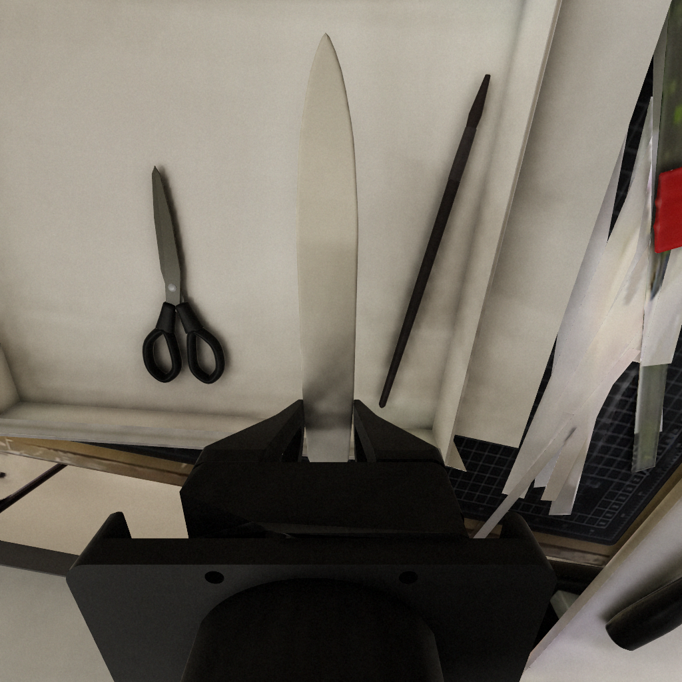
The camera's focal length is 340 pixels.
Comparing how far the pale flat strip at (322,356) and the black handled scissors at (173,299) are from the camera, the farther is the black handled scissors.
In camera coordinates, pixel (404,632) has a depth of seven centimetres.
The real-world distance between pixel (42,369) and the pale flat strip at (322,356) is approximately twenty-two centimetres.
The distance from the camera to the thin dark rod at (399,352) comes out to twenty-two centimetres.
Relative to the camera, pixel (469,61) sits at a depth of seventeen centimetres.
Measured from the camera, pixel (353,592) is seven centimetres away.
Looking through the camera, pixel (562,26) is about sixteen centimetres away.
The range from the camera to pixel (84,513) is one hundred forty-two centimetres.
